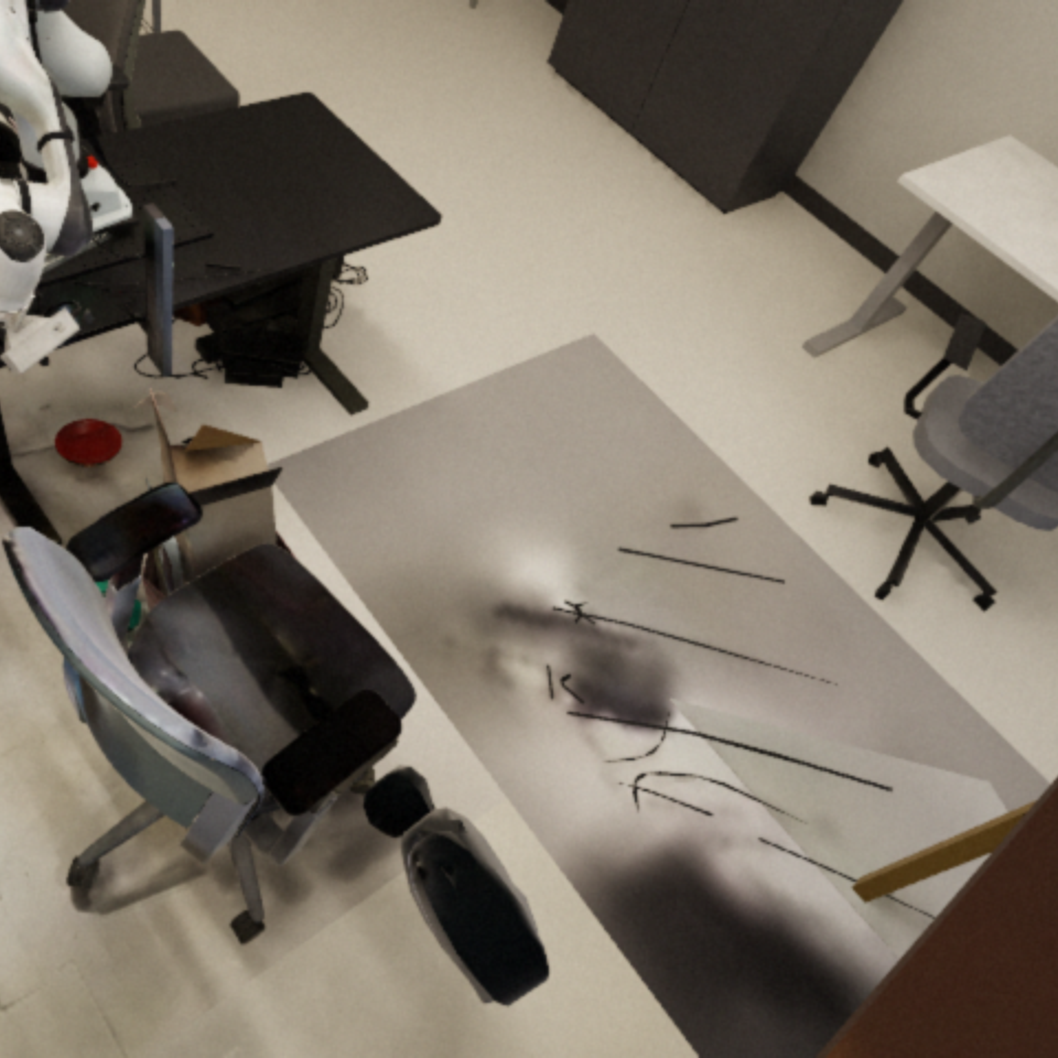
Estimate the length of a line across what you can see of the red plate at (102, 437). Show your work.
Actual span ≈ 17.2 cm
Edges: (55, 441), (120, 441)
Apparent span = 120 - 55 = 65 px
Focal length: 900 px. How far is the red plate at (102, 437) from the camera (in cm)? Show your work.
Distance from the camera = focal length × actual span / apparent span = 900 × 17.2 / 65 = 238.2 cm
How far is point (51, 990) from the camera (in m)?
1.77
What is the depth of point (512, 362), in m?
3.12
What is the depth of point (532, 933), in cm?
135.7
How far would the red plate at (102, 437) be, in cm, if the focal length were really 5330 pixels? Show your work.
Distance from the camera = focal length × actual span / apparent span = 5330 × 17.2 / 65 = 1410.4 cm
